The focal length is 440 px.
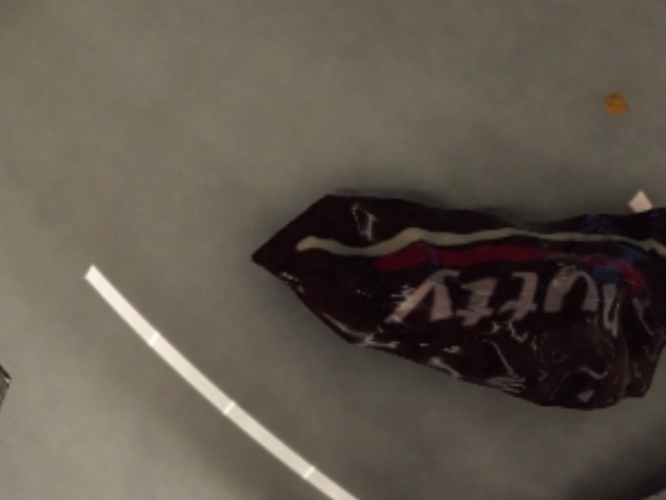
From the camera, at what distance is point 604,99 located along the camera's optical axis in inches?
3.22

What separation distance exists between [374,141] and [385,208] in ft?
0.053

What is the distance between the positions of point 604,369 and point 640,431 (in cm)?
3.9

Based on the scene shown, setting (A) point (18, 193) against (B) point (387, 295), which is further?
(A) point (18, 193)

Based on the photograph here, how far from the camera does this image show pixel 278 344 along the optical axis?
9.2 cm

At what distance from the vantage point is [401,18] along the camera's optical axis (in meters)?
0.087

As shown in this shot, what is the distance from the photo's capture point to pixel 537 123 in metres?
0.084

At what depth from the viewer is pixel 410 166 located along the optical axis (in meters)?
0.087

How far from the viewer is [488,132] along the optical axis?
85 mm

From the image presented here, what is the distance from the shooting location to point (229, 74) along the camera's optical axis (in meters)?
0.091

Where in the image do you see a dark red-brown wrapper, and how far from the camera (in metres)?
[550,300], 0.065 metres

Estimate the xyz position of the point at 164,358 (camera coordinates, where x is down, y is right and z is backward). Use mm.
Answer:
(24, -40, -95)

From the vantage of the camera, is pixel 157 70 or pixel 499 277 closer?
pixel 499 277

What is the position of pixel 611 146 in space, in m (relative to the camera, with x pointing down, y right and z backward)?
(-0.025, 0.061, -0.082)

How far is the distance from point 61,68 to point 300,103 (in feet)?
0.229

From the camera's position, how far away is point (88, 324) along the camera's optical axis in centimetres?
9.7

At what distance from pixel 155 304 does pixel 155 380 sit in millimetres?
18
